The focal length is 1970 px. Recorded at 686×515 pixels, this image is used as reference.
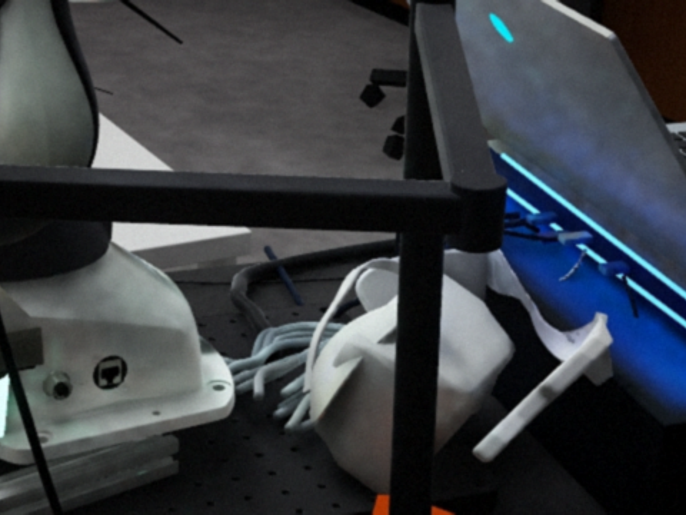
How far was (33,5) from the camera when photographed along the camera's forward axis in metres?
0.888

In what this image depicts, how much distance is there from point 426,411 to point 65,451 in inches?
10.08

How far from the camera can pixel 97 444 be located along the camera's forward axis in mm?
1221

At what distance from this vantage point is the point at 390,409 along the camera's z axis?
1.245 m

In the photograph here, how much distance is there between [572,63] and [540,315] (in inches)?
7.40

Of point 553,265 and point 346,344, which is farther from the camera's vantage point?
point 553,265

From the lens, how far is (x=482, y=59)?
1.441 m

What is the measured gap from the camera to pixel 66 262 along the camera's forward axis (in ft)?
3.944

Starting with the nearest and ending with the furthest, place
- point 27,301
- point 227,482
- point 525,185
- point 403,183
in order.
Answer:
point 403,183, point 27,301, point 227,482, point 525,185

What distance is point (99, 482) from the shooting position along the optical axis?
1.249 m

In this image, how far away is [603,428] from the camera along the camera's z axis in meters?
1.286

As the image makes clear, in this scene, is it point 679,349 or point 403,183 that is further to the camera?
point 679,349

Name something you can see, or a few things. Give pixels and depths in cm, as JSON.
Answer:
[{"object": "coiled grey cable", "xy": [256, 374], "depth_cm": 134.2}, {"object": "white vr headset", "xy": [470, 385], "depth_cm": 125.6}]

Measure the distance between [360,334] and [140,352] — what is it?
0.460 feet

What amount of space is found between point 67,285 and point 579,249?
43.0 centimetres

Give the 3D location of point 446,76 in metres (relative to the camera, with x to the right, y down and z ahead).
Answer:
(0.046, -0.080, 0.872)

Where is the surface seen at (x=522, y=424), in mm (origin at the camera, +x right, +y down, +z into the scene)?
(112, 104, 1230)

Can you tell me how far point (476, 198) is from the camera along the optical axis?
73.5 centimetres
